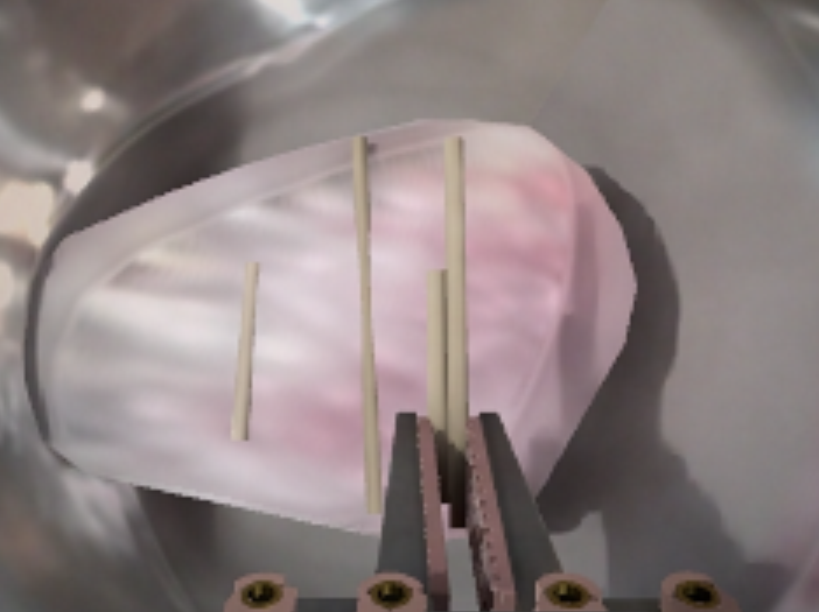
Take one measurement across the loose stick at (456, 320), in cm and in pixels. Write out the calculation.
Real size ≈ 8.2 cm
Edges: (454, 137), (459, 527)
Apparent size = sqrt((459 - 454)^2 + (527 - 137)^2) = 390 px
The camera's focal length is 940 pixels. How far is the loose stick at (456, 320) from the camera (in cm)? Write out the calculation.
Depth = focal length * real size / apparent size = 940 * 8.2 / 390 = 19.8 cm
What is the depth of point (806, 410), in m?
0.230
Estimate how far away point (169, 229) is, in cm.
26.6
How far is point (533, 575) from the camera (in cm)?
14.5
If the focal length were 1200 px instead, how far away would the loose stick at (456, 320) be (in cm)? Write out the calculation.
Depth = focal length * real size / apparent size = 1200 * 8.2 / 390 = 25.2 cm
